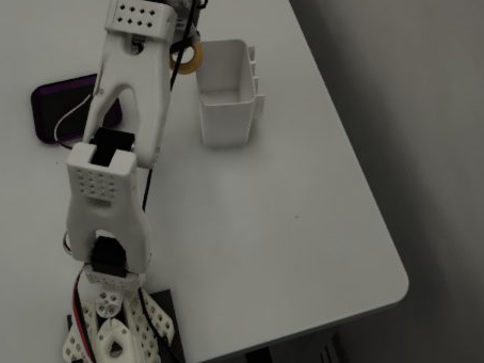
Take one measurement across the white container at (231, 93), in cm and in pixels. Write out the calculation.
Actual span ≈ 13.0 cm
Edges: (225, 38), (237, 145)
Span in the image = sqrt((237 - 225)^2 + (145 - 38)^2) = 108 px
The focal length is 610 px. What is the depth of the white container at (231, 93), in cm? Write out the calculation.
Depth = focal length * actual span / span in the image = 610 * 13.0 / 108 = 73.4 cm
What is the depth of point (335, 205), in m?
0.72
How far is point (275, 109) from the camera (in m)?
0.79
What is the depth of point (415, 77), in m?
0.71
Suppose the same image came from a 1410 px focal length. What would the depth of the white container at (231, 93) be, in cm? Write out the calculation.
Depth = focal length * actual span / span in the image = 1410 * 13.0 / 108 = 169.7 cm
